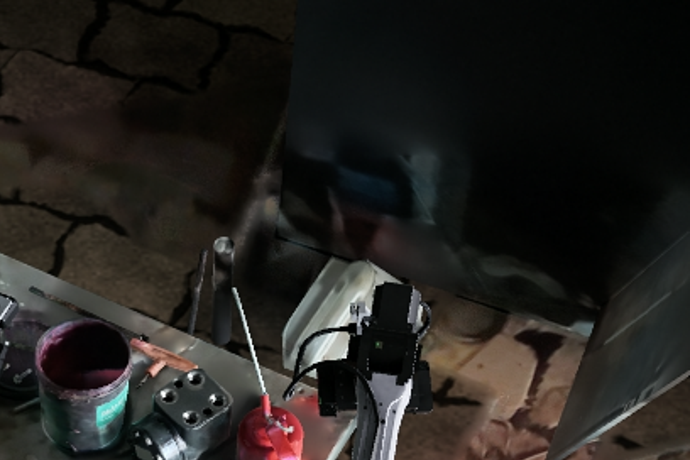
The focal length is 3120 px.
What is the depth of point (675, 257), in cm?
456.3
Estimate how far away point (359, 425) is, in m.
3.635
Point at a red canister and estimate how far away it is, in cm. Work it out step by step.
Location: (283, 457)
Edges: (236, 451), (300, 451)
Apparent size = 300 - 236 = 64 px
Physical size: about 8.6 cm
Distance from the camera = focal length * physical size / apparent size = 3120 * 8.6 / 64 = 419.2 cm
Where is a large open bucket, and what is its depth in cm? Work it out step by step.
Location: (71, 384)
Edges: (83, 317), (83, 451)
Apparent size = 451 - 317 = 134 px
Physical size: about 18.3 cm
Distance from the camera = focal length * physical size / apparent size = 3120 * 18.3 / 134 = 426.1 cm
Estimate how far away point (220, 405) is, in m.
4.219
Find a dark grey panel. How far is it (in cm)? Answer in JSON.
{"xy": [623, 352], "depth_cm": 453.2}
